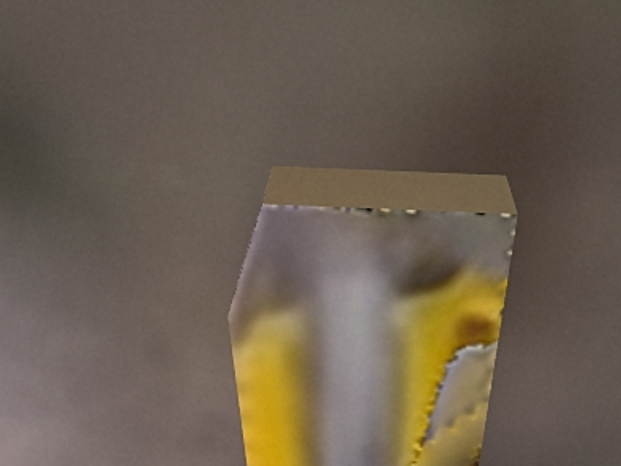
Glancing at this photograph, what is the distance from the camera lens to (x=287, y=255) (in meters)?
0.10

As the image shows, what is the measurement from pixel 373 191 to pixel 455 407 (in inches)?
1.41

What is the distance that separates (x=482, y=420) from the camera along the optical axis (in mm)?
116

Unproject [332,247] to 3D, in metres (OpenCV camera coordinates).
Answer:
(0.003, 0.002, 0.102)

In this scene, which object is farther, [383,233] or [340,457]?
[340,457]

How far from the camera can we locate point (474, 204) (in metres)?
0.10

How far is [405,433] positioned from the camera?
0.12 m

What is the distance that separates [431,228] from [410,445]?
0.04 m

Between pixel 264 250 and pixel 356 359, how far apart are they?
0.071ft

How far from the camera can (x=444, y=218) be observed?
99 millimetres

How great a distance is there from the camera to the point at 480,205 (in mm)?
100

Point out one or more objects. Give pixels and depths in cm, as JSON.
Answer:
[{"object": "long yellow block", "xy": [397, 455], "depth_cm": 12.1}]

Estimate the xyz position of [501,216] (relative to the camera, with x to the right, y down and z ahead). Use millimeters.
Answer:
(24, -2, 98)

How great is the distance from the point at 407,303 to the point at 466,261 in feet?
0.03

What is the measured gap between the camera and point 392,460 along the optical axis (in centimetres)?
12.2

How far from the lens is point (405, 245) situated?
10.1 centimetres
